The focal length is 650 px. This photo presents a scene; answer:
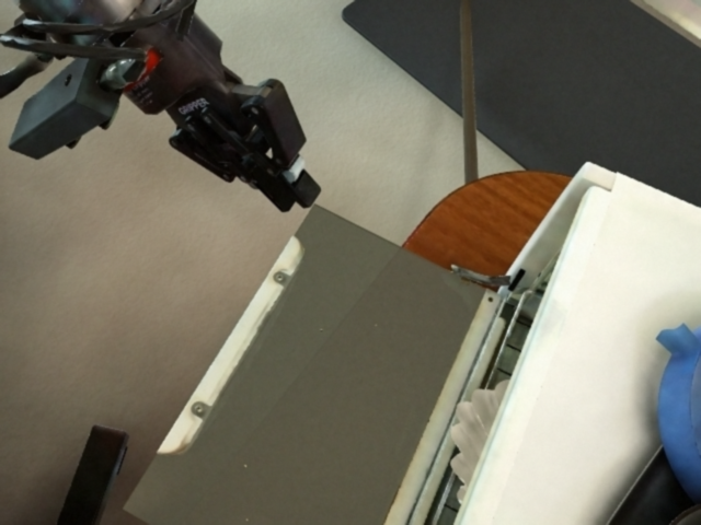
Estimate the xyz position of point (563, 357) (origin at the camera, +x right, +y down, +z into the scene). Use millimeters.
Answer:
(108, 48, 330)

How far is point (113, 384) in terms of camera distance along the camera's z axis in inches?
49.98

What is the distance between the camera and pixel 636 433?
316mm

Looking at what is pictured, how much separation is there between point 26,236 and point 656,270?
1349mm

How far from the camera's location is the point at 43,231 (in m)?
1.402

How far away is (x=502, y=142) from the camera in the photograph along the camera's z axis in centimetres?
159.4

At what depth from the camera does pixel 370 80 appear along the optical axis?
1.670 m

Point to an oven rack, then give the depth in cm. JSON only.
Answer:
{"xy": [532, 292], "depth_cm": 48.6}

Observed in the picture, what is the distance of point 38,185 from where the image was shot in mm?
1451

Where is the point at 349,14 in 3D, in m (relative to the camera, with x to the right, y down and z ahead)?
(-0.001, -0.663, 1.739)

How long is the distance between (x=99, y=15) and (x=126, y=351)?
101.3 centimetres

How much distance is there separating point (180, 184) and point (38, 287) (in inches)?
14.60

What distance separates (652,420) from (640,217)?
118 millimetres

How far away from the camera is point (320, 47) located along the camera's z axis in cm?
170.5

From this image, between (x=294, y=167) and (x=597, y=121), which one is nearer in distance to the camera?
(x=294, y=167)

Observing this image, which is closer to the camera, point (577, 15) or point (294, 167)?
point (294, 167)

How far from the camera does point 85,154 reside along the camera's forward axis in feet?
4.913

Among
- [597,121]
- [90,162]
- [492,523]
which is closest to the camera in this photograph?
[492,523]
